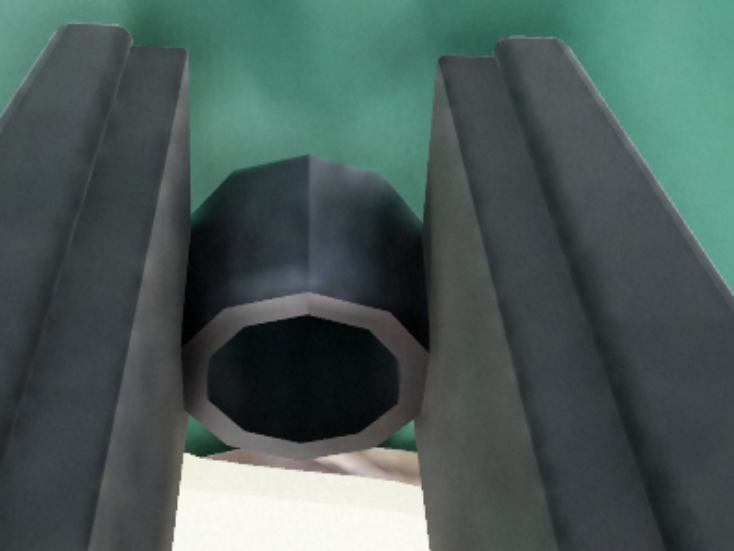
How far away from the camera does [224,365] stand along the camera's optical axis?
76mm

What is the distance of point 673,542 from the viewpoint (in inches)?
1.48

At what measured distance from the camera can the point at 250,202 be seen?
72 mm

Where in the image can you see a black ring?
(344, 287)

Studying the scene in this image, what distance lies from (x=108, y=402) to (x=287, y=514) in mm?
63

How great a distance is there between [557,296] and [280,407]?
31mm

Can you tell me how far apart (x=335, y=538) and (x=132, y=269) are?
0.060 metres

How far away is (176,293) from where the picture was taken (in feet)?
0.215

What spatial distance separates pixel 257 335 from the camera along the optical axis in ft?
0.263

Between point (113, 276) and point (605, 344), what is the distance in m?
0.018

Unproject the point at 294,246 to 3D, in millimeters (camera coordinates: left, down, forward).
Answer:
(4, -2, 69)

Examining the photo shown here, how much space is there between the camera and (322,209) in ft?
0.232

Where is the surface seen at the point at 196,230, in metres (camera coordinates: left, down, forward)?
(0.010, -0.003, 0.074)

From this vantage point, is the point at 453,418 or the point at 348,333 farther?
the point at 348,333

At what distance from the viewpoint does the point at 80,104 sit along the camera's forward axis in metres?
0.060

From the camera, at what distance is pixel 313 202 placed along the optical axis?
71mm

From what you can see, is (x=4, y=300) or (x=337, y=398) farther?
(x=337, y=398)

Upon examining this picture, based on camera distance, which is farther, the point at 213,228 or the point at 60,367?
the point at 213,228
